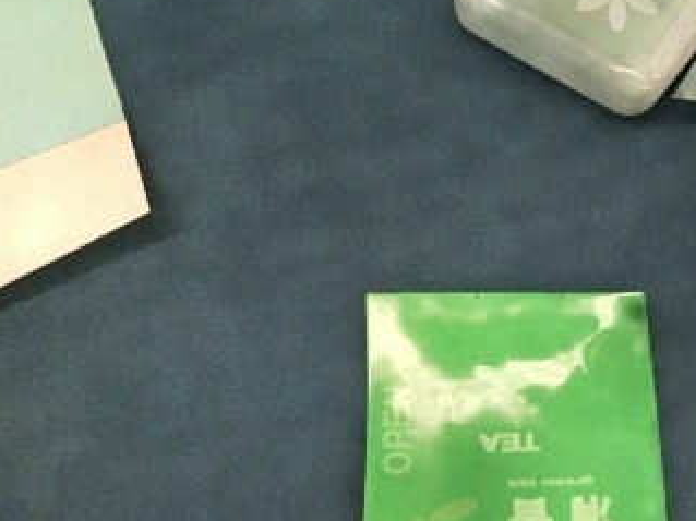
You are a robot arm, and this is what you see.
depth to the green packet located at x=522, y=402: 12 centimeters
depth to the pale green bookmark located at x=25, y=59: 20 centimeters
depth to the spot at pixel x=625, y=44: 12 centimeters
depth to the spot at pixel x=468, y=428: 12 centimeters
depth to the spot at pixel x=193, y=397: 16 centimeters
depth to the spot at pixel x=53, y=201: 18 centimeters
